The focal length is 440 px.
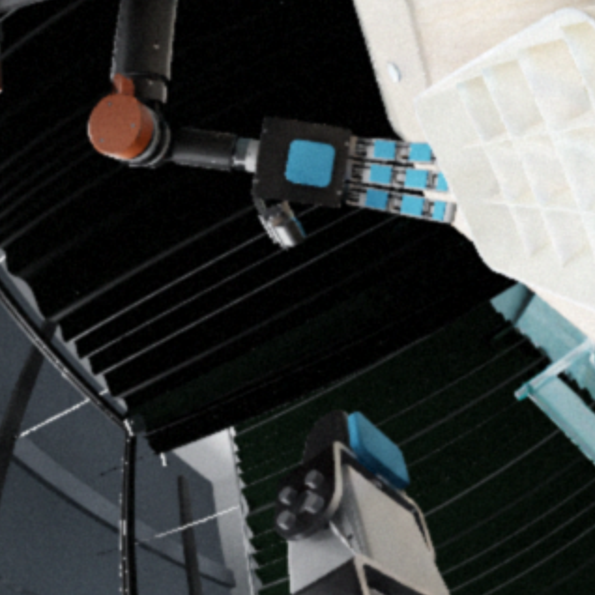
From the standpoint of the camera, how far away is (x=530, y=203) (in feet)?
1.111

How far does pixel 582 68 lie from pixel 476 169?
0.770 ft

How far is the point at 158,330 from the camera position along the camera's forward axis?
6.289ft

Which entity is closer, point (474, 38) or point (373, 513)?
point (373, 513)

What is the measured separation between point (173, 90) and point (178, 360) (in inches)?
44.93

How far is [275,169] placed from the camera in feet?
1.748

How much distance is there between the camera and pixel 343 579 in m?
0.060

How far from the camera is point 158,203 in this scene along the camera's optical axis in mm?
1649

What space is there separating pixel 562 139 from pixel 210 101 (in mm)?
1426

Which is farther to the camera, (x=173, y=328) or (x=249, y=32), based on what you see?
(x=173, y=328)

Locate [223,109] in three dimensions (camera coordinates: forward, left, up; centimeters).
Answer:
(147.0, 28.8, 65.1)

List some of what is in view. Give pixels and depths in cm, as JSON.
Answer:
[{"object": "cream divided box", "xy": [564, 116], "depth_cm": 24.5}]

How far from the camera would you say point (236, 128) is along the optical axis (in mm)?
1511

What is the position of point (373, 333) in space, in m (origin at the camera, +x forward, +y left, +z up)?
(2.045, -0.349, -0.173)

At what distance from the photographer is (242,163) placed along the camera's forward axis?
0.535m

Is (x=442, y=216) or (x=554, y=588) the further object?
(x=554, y=588)

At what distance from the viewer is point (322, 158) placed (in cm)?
52.4

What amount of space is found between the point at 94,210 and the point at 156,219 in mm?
253
